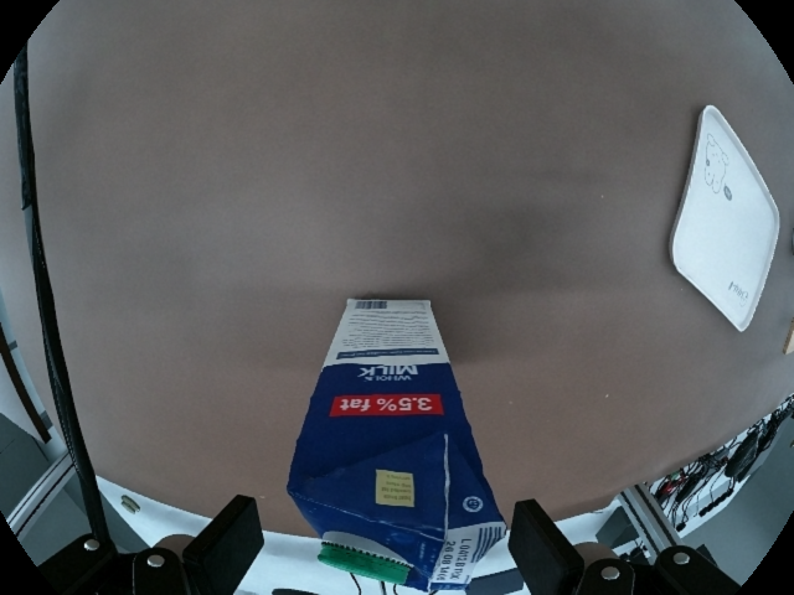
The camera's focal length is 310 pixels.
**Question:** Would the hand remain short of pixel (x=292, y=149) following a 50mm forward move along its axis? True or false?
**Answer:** true

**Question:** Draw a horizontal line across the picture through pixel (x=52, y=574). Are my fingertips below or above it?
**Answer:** above

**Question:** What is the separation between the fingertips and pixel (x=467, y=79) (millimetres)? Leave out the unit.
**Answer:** 282

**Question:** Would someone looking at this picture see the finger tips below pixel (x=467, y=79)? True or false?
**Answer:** true

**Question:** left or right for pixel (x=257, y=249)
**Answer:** left

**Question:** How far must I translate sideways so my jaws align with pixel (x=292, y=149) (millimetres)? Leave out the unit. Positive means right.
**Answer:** -80

